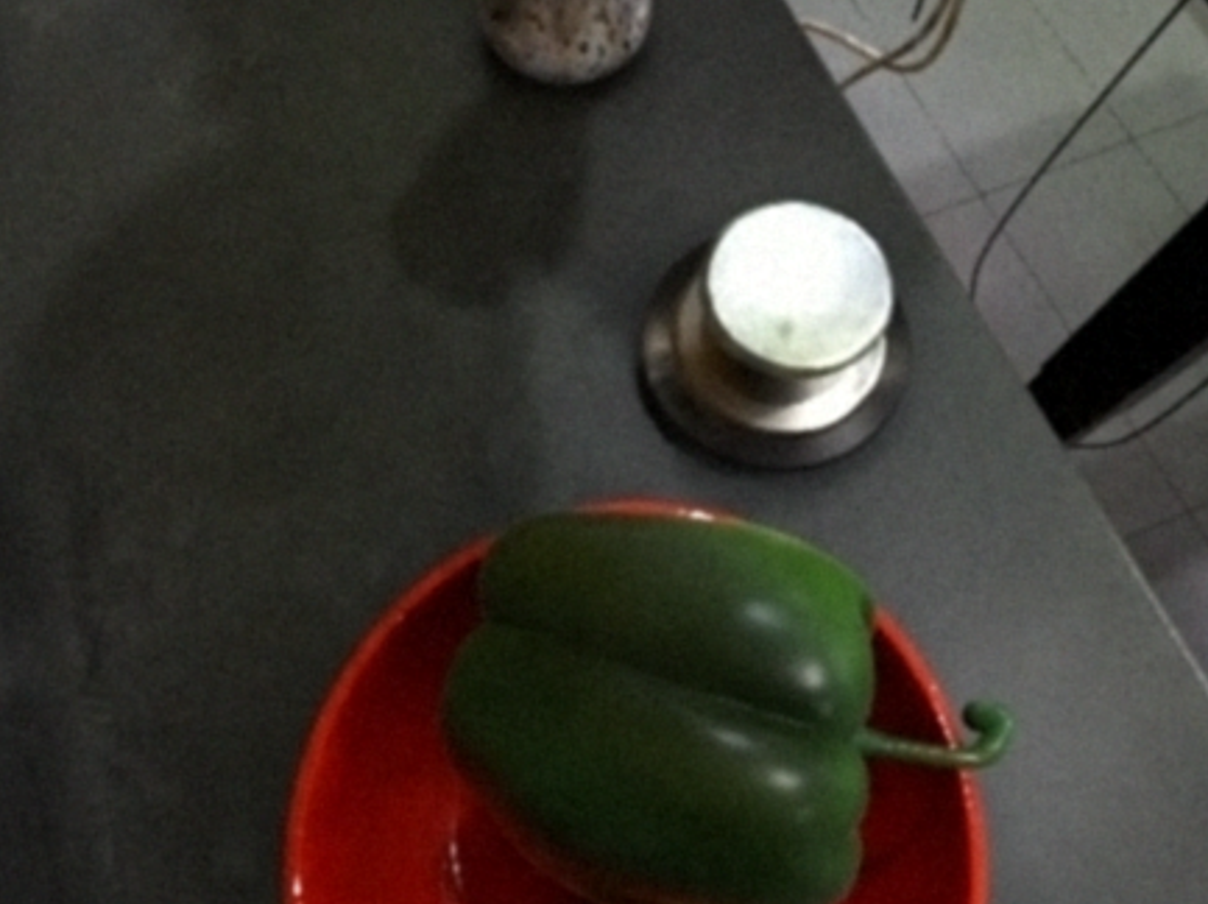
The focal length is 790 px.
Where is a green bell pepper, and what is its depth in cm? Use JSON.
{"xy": [634, 754], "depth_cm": 12.6}
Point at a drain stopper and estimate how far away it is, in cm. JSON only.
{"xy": [813, 350], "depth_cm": 20.2}
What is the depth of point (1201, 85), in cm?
138.6
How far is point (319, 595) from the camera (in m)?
0.225
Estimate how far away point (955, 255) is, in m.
1.273
